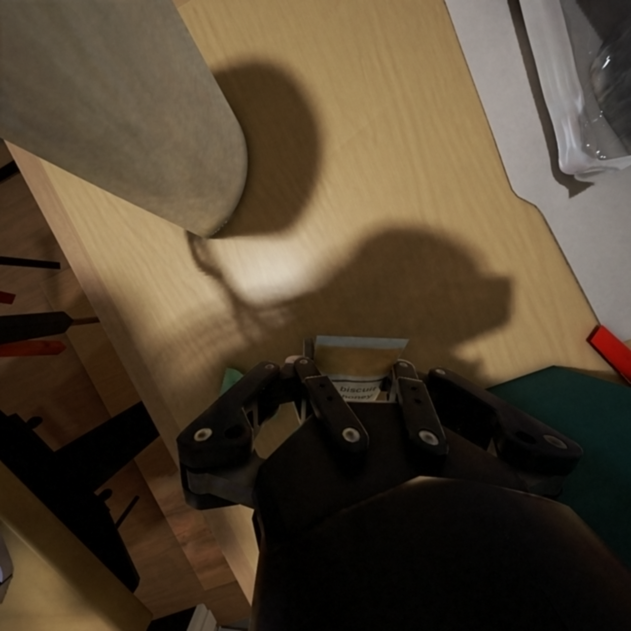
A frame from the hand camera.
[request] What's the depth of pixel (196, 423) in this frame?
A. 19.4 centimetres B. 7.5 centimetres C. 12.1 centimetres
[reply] B
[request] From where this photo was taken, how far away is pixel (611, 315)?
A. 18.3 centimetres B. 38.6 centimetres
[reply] A
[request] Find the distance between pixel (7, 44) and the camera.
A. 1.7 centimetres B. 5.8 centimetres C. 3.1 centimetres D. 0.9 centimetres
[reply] B
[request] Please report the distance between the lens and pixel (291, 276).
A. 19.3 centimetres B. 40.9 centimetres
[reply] A
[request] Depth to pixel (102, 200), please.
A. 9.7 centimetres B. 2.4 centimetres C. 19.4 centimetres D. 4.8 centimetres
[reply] C
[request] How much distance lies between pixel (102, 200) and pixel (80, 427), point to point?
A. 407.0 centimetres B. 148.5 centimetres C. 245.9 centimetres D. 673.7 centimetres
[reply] B
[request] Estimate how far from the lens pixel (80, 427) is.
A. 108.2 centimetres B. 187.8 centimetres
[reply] A
